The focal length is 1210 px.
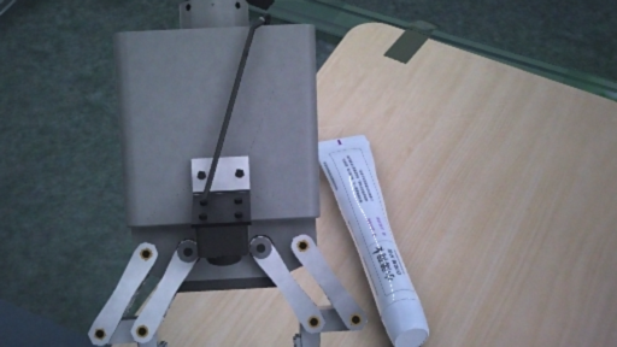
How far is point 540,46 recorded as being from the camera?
1.938 m

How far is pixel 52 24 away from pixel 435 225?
1.197 m

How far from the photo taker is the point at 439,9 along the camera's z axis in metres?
1.996

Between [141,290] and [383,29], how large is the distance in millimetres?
669

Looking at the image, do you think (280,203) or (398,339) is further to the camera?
(398,339)

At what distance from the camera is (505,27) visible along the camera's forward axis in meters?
1.969

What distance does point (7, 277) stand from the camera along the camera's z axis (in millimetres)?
1601

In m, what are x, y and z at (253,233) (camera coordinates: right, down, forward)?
(-0.027, 0.029, 0.586)

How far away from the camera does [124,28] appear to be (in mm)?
1947

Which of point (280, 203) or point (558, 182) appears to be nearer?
point (280, 203)

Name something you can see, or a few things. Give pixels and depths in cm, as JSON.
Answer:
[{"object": "white toothpaste tube", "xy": [362, 180], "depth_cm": 89.4}]

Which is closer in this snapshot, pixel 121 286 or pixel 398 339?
pixel 121 286

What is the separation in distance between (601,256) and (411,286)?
0.510 feet

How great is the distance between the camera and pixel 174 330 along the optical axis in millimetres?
832

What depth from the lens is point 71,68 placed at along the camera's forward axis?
74.03 inches

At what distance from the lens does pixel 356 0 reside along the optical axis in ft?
6.584

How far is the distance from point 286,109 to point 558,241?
0.379 metres

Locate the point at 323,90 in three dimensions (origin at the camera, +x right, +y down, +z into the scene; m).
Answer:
(0.012, -0.068, 0.998)
